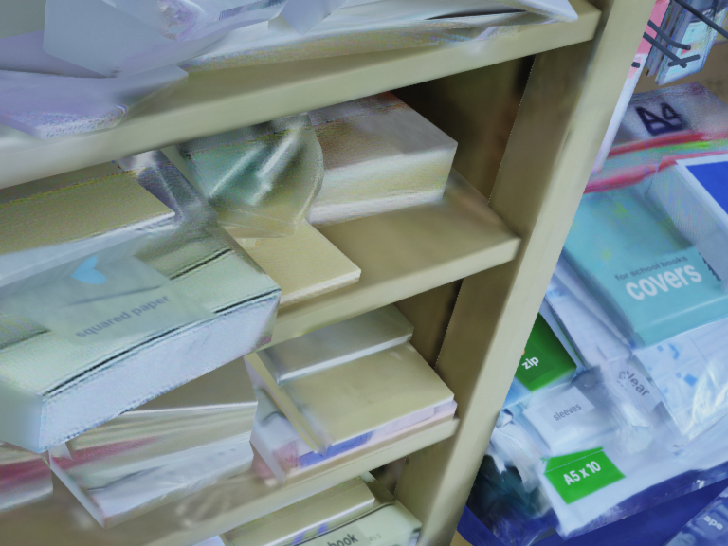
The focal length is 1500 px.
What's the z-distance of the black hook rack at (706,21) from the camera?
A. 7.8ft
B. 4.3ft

B.

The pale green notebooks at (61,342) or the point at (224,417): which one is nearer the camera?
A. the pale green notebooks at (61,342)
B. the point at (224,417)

A.

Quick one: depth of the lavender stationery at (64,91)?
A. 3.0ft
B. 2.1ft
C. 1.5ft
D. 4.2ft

A.

